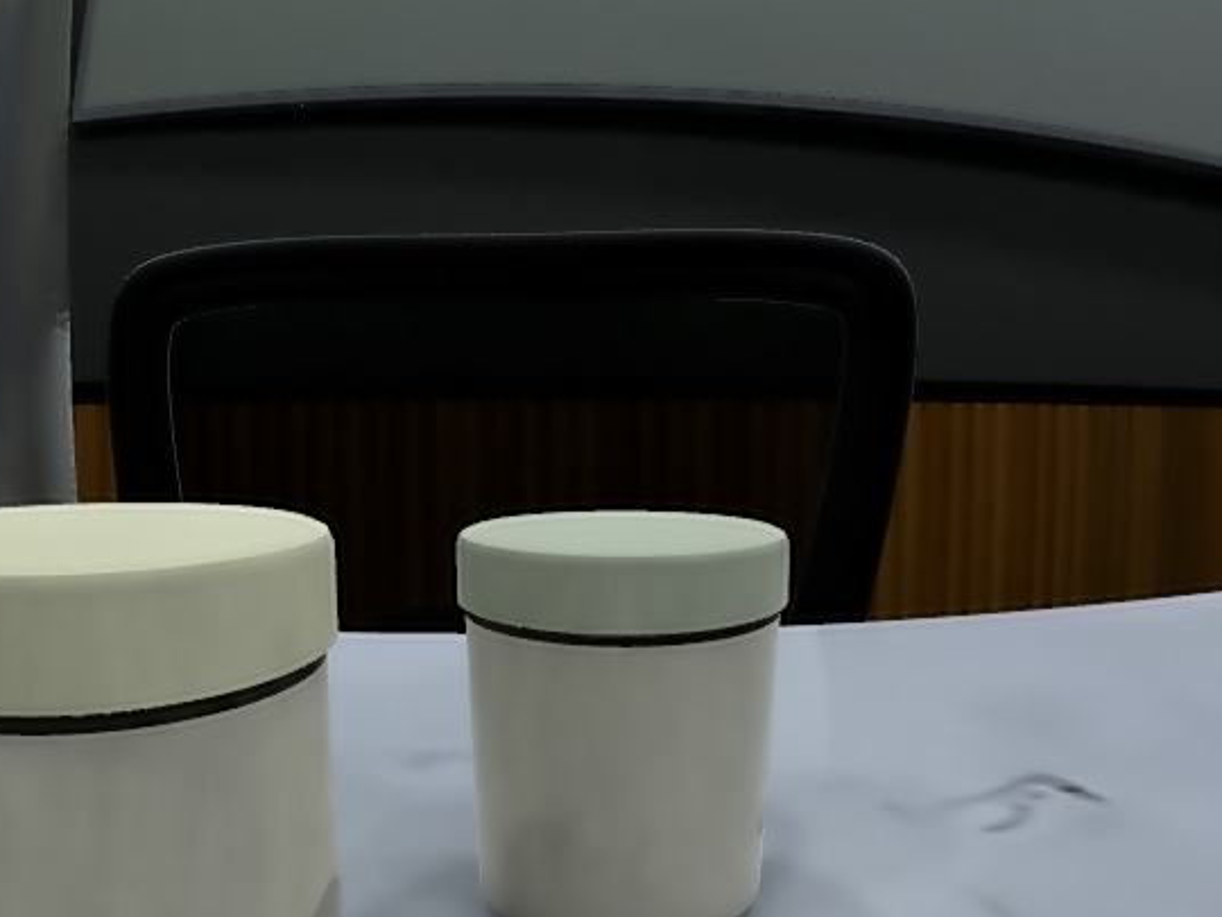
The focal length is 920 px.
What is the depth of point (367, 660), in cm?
29.7
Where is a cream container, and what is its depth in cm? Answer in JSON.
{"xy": [639, 750], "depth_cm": 12.2}
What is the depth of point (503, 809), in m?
0.131
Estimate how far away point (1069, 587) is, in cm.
127.4
